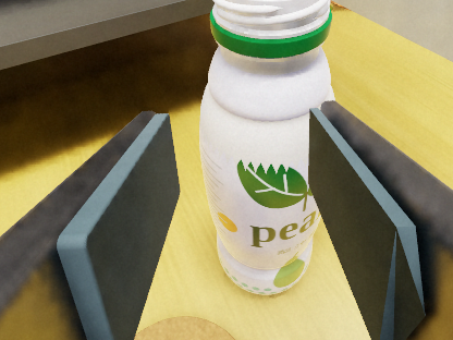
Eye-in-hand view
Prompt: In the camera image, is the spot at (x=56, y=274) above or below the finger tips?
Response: Below.

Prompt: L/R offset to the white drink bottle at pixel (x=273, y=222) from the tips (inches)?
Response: Right: 0.6 in.

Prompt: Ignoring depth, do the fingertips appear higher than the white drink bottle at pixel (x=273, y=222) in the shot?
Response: Yes.

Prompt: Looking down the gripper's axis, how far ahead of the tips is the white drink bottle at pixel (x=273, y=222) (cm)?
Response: 4.5 cm.

